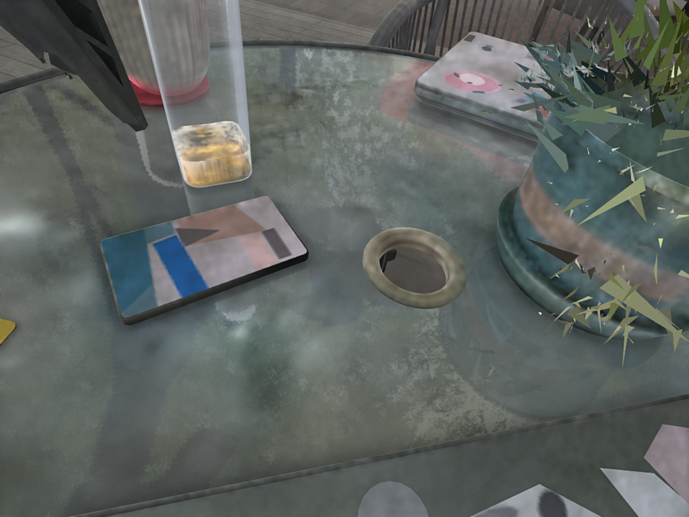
Can you tell how far the clear bottle at pixel (208,36) is from the camera (inches)? Just the number.
8.0

Depth to the potted plant at pixel (612,200), please. (Unit: inches) Just the number.
5.3

Depth check: which is nearer the camera, the small colourful slab at pixel (181,271) or the tan hole collar at pixel (446,255)?
small colourful slab

Estimate how far the small colourful slab at pixel (181,271) lies from the chair at pixel (406,9) in the physical scene. (Unit: inches) Just the number.
28.1

Distance from the potted plant at pixel (612,200) to the tan hole collar at pixel (446,255) (inches)? Just the number.
4.8

For this image, determine the depth of the chair at pixel (406,9). (Unit: inches) Just the number.
27.6

How far does point (611,425) lie from the point of view of this shot (inches)? Just the number.
6.3

Find the distance between point (655,195) and the camera. (Unit: inches) Just the number.
6.1

